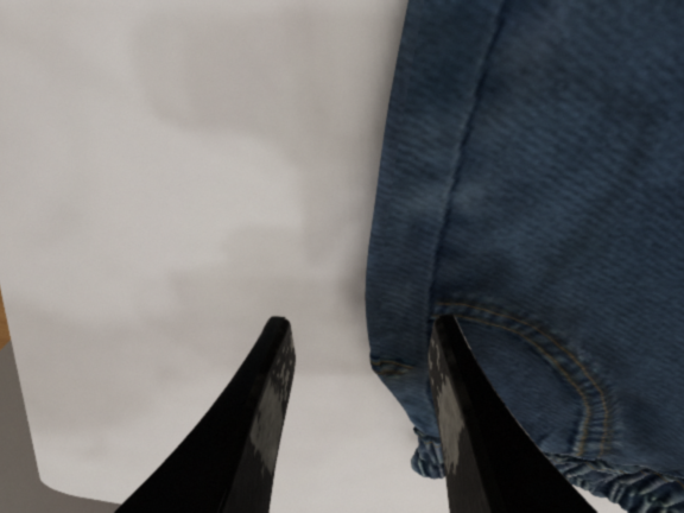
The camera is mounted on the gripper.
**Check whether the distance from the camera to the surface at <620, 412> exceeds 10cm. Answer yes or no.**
yes

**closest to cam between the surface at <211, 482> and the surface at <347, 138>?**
surface at <211, 482>

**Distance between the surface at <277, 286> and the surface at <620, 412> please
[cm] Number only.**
14.9

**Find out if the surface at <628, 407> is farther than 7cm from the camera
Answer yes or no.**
yes

